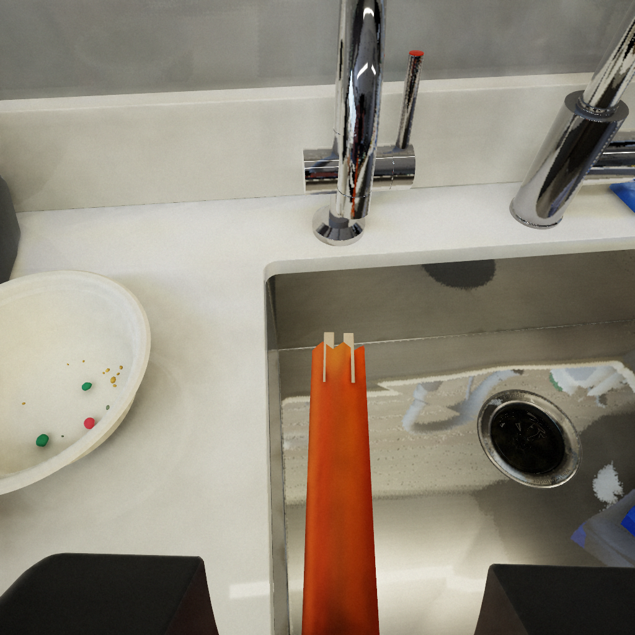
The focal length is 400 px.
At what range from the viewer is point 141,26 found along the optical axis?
307 millimetres

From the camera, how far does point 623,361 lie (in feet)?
1.663

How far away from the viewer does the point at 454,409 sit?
1.555 feet

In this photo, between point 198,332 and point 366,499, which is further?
point 198,332

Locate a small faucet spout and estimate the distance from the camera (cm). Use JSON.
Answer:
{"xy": [361, 109], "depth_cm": 16.8}

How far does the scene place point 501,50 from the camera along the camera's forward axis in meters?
0.345

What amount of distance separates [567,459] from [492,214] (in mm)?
279

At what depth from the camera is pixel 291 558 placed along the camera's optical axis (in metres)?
0.385

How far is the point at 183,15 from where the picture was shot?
304 mm

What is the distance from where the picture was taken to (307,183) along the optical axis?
33.3 centimetres

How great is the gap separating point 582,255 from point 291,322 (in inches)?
12.52

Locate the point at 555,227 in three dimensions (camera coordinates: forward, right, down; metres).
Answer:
(0.400, 0.236, -0.089)

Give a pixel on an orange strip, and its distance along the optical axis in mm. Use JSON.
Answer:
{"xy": [340, 394], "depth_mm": 182}

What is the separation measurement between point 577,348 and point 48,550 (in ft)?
1.886

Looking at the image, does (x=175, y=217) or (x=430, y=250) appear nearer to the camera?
(x=430, y=250)

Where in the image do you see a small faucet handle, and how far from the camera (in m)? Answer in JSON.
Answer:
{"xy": [403, 139], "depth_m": 0.326}

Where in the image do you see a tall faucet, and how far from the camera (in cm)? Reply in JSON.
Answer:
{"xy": [562, 172], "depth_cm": 35.0}

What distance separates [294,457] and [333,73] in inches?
14.79

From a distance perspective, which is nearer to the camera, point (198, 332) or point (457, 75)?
point (198, 332)

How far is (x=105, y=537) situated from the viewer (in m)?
0.246

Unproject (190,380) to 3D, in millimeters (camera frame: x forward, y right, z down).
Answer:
(306, -97, 48)
